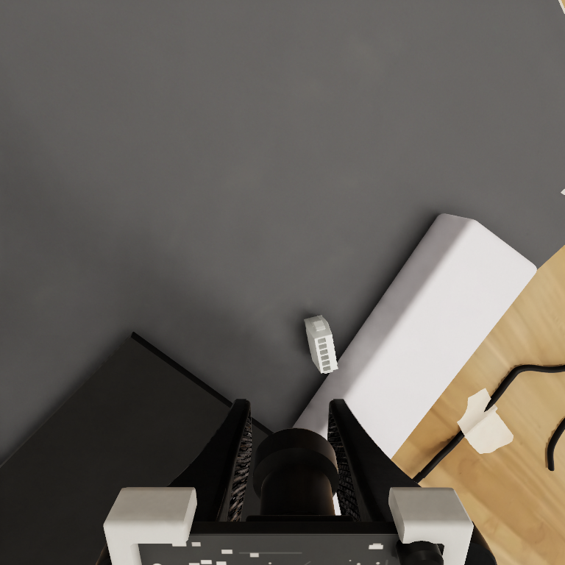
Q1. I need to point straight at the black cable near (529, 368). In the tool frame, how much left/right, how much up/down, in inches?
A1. 6.8 inches right; 1.4 inches down

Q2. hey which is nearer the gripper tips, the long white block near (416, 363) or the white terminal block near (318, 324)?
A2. the white terminal block

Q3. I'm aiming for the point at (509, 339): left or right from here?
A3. right

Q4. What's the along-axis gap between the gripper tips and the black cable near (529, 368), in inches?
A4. 3.7 inches

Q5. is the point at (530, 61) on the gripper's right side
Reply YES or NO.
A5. YES

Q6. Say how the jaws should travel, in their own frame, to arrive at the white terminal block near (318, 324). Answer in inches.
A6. 0.6 inches right; 0.7 inches up; 2.0 inches forward

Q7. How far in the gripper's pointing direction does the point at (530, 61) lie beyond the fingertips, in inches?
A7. 3.4 inches

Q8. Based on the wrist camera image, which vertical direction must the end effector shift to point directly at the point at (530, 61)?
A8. up

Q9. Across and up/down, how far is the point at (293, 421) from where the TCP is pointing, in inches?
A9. 0.2 inches right; 2.4 inches down

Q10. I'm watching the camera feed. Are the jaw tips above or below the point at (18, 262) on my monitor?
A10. below

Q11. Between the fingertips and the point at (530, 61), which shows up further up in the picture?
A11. the point at (530, 61)

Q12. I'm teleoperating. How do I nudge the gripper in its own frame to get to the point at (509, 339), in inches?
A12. 6.1 inches right; 0.5 inches down; 3.7 inches forward

